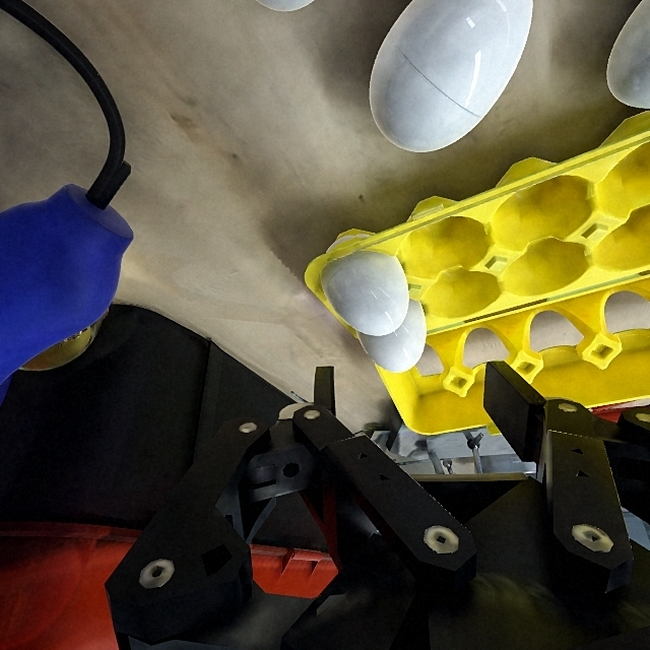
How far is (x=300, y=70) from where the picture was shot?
0.166 meters

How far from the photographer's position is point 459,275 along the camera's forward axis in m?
0.266

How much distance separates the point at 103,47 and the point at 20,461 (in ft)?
0.695

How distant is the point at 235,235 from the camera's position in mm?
243

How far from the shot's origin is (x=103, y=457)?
0.757ft

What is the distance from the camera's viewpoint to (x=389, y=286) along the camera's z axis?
0.668 feet

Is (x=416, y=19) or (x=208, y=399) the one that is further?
(x=208, y=399)

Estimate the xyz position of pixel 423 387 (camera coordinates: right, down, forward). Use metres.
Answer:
(0.087, 0.055, 0.355)

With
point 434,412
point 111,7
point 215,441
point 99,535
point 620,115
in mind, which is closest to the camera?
point 215,441

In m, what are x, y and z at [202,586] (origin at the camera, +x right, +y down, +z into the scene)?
(-0.020, 0.044, 0.067)

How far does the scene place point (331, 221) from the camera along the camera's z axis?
235mm

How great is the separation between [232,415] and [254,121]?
9.39 inches

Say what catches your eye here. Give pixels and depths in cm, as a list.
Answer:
- white egg (450,47): 12.3 cm
- blue tool handle (39,277): 15.6 cm

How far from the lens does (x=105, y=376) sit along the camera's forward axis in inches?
10.14

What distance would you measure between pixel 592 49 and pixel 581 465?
16.7cm

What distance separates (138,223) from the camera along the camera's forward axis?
23.5cm

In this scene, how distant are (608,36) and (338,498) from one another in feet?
0.649

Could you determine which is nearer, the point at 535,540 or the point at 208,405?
the point at 535,540
